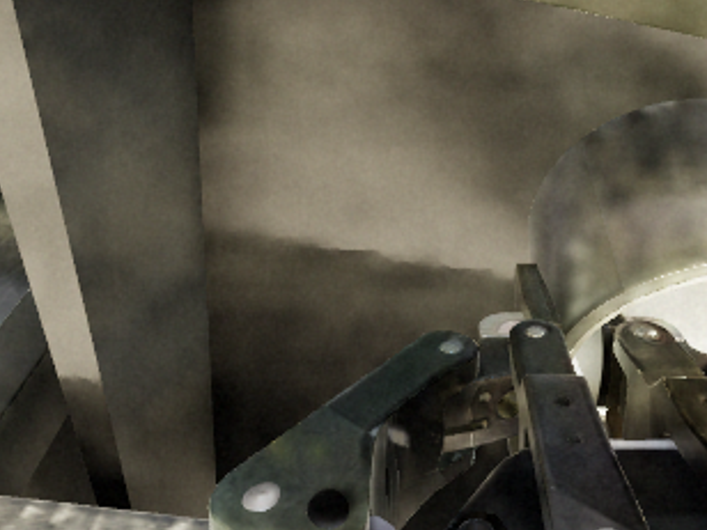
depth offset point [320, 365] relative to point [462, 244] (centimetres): 6.9
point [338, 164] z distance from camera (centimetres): 22.2
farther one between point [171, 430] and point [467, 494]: point [467, 494]
